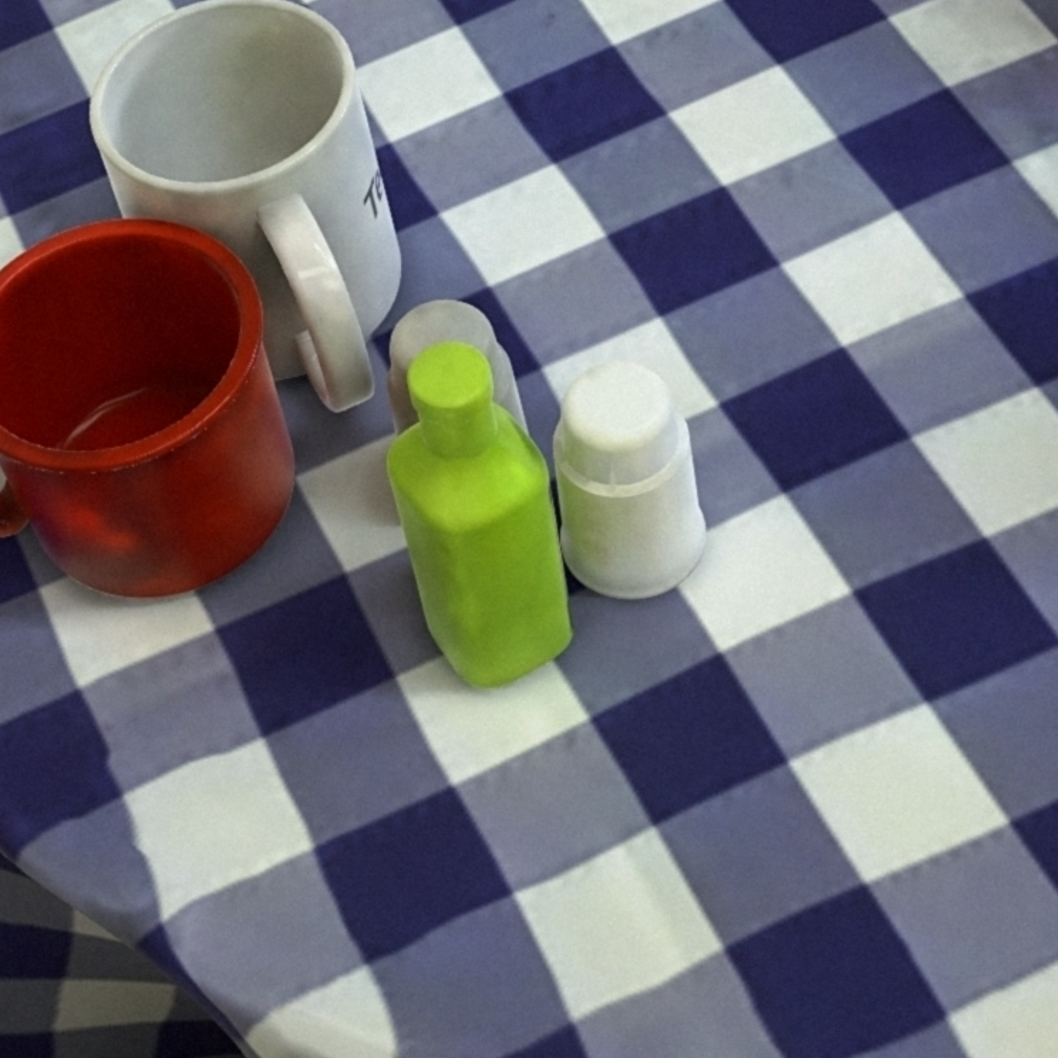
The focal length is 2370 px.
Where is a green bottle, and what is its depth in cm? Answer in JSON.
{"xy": [435, 474], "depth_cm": 63.2}
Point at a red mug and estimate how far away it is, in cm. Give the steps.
Location: (151, 396)
Endpoints: (88, 587), (163, 220)
Apparent size = √((163 - 88)² + (587 - 220)²) = 375 px
Real size ≈ 11.4 cm
Distance from the camera = focal length × real size / apparent size = 2370 × 11.4 / 375 = 72.0 cm
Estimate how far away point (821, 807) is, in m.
0.657
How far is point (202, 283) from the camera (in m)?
0.724
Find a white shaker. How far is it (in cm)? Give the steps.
Location: (619, 437)
Endpoints: (557, 485), (693, 474)
Apparent size = √((693 - 557)² + (485 - 474)²) = 136 px
Real size ≈ 3.9 cm
Distance from the camera = focal length × real size / apparent size = 2370 × 3.9 / 136 = 68.0 cm
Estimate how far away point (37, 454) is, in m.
0.671
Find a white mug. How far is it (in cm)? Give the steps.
Location: (285, 181)
Endpoints: (200, 3), (291, 376)
Apparent size = √((291 - 200)² + (376 - 3)²) = 384 px
Real size ≈ 12.2 cm
Distance from the camera = focal length × real size / apparent size = 2370 × 12.2 / 384 = 75.3 cm
